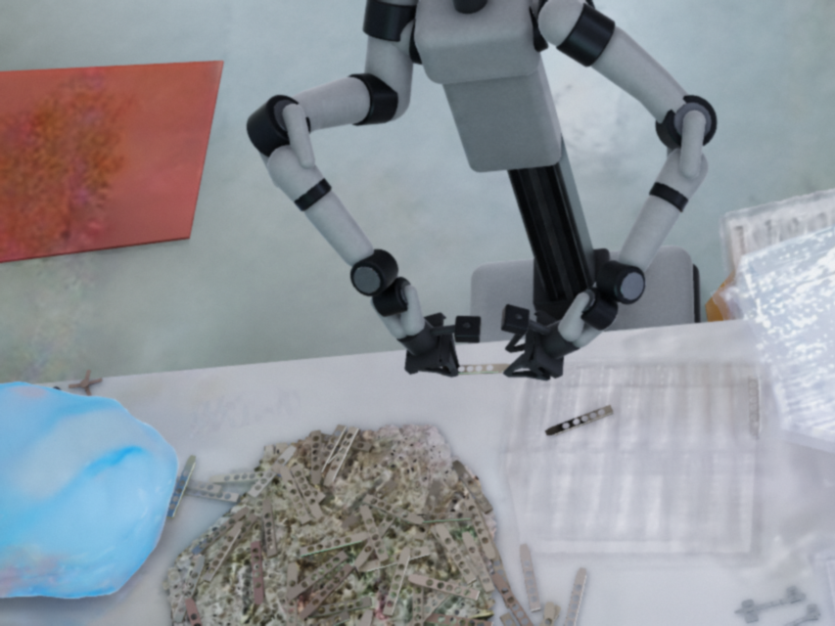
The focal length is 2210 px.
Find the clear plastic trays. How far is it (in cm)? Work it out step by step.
Pixel: (582, 487)
Edge pixels: (494, 461), (768, 461)
Size in the image = 768 − 494 = 274 px
Real size ≈ 45.9 cm
Depth = focal length × real size ÷ size in the image = 2210 × 45.9 ÷ 274 = 370.2 cm
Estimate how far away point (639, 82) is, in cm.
358.0
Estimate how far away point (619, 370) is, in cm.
377.1
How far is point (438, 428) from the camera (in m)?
3.78
